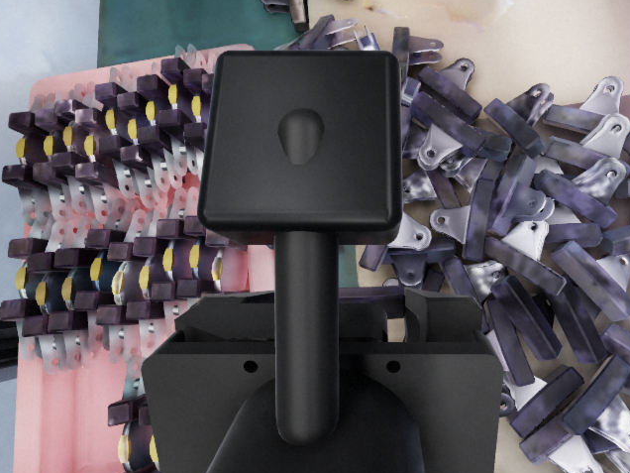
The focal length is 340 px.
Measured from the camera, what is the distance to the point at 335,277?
0.245 feet

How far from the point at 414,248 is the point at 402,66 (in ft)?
0.464

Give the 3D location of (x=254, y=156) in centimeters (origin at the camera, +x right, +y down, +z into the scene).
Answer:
(-1.1, -1.6, 7.2)

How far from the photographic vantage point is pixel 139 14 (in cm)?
39.3

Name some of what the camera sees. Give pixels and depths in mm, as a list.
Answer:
- metal clip [456, 221]: 236 mm

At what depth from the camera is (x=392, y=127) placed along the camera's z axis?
2.69 inches

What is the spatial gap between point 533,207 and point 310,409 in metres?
0.201

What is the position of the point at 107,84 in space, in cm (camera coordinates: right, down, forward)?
(-15.4, -11.9, 30.2)

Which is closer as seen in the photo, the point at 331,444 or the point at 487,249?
the point at 331,444

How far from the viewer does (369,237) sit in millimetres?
74

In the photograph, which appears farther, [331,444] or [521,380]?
[521,380]

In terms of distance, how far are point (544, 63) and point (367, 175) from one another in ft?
1.003

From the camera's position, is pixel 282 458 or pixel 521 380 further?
pixel 521 380

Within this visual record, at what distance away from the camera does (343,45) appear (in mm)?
313

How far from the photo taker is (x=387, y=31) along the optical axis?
0.303 meters

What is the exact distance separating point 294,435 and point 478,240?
0.663ft

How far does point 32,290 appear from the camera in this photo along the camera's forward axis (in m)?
0.304

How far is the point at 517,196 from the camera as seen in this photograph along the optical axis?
0.216m
